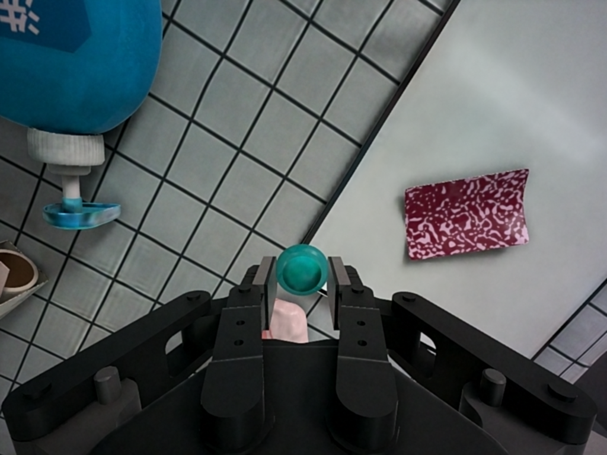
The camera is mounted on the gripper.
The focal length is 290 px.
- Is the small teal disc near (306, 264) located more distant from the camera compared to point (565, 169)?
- No.
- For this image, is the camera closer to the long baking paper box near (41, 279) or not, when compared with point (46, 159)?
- No.
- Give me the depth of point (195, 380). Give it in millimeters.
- 71 millimeters.
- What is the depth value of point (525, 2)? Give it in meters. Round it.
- 0.18 meters.
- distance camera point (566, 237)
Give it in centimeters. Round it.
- 22 centimeters.
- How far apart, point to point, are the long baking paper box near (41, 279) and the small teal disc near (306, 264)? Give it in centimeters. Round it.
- 23 centimeters.
